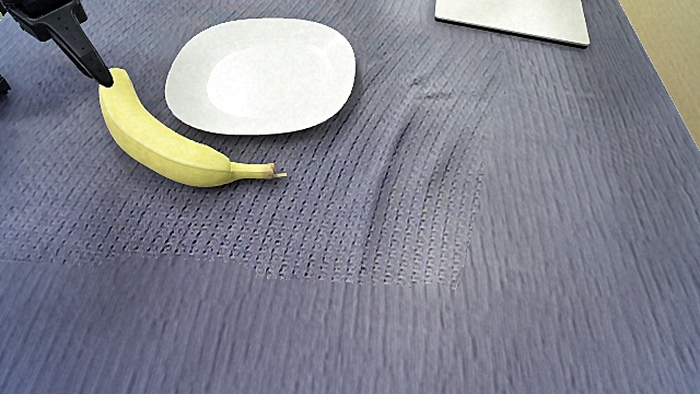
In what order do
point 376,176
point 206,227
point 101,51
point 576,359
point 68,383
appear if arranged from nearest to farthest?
point 68,383, point 576,359, point 206,227, point 376,176, point 101,51

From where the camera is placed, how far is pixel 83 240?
419 millimetres

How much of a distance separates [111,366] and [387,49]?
0.45m

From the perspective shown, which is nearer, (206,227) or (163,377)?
(163,377)

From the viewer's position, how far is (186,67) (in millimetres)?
542

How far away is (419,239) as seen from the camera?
0.43 metres

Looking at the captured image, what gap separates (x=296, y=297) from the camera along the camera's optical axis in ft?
1.29

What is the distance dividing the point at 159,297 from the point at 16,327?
0.10 metres

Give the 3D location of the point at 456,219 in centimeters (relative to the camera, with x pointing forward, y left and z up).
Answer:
(44.6, -9.7, -2.0)

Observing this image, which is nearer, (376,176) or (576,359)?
(576,359)

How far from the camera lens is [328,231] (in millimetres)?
433

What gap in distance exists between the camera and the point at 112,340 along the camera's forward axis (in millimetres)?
367

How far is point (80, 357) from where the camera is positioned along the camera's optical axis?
14.11 inches

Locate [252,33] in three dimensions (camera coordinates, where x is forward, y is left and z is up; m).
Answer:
(0.589, 0.118, 0.197)

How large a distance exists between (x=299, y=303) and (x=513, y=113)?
31.7cm

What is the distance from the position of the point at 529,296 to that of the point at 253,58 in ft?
1.29

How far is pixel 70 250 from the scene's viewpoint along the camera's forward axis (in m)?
0.41
